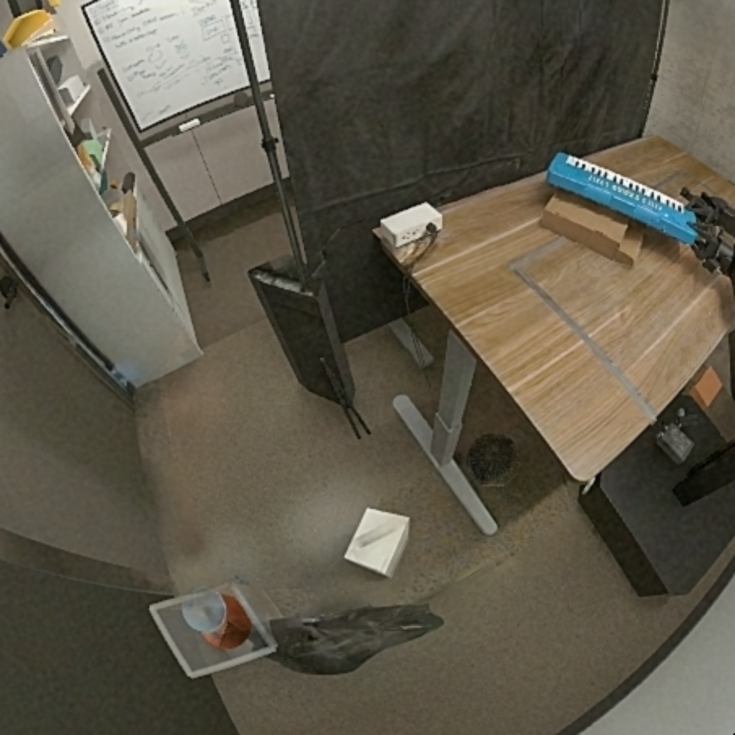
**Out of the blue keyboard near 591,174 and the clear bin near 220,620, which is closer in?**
the blue keyboard

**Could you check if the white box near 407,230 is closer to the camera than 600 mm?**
no

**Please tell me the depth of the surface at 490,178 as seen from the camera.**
1074 mm

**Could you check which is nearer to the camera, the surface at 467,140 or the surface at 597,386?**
the surface at 597,386

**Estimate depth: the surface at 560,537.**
1282 mm

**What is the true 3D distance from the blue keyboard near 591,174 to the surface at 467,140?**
350 mm

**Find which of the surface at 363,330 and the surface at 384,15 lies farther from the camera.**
the surface at 363,330

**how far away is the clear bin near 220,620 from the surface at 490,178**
1617 mm

